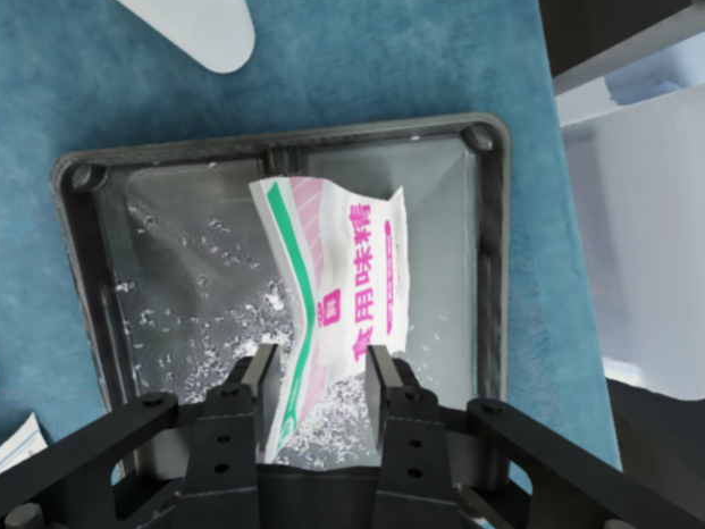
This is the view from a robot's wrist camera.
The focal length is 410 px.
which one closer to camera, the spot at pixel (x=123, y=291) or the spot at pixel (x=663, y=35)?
the spot at pixel (x=123, y=291)

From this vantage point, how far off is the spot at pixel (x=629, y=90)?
71.0 cm

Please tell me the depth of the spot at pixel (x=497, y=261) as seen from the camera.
27.0 cm

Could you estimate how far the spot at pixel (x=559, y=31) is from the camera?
41.8 cm

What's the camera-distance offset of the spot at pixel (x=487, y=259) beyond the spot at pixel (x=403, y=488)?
21.4 cm

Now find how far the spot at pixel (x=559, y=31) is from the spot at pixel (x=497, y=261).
27.5 cm

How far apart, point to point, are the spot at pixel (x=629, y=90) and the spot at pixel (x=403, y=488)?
82.2 cm

